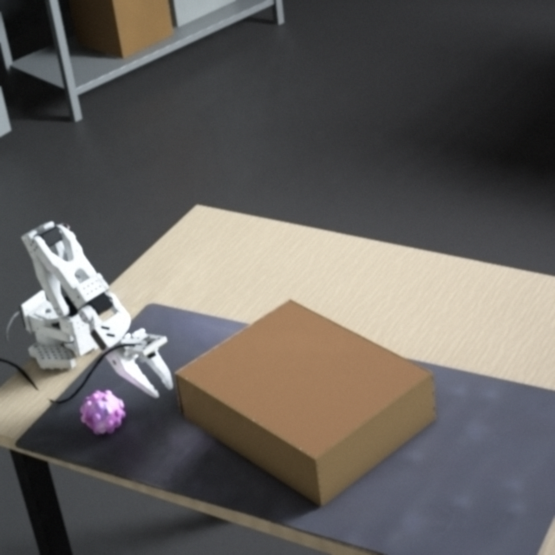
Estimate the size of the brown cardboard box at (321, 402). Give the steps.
True size ≈ 31.6 cm
Opposite edges: (224, 340), (394, 450)
Size in pixels = sqrt((394 - 224)^2 + (450 - 340)^2) = 202 px
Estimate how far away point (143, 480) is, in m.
1.866
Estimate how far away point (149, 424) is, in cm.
197.0
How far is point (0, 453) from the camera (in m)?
3.100
